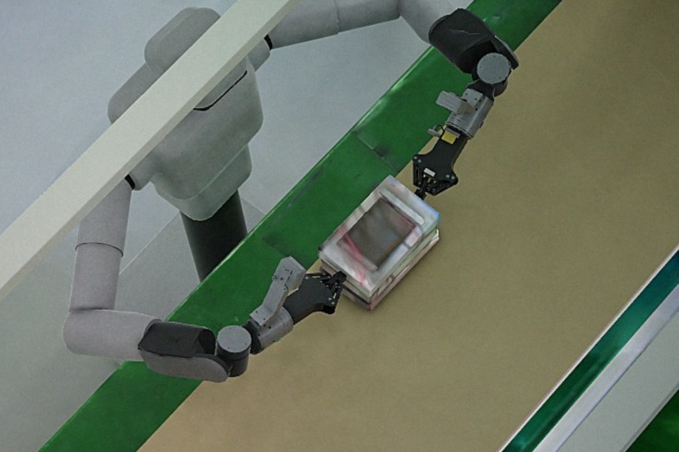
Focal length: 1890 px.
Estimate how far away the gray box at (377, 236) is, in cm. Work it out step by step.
Physical size ≈ 20.0 cm
Endpoints: (343, 273), (416, 195)
Size in pixels = √((416 - 343)² + (273 - 195)²) = 107 px
Distance from the camera = focal length · physical size / size in pixels = 1890 · 20.0 / 107 = 353.3 cm
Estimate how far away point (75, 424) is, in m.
3.828
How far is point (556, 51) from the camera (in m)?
3.612
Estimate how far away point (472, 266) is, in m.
3.432
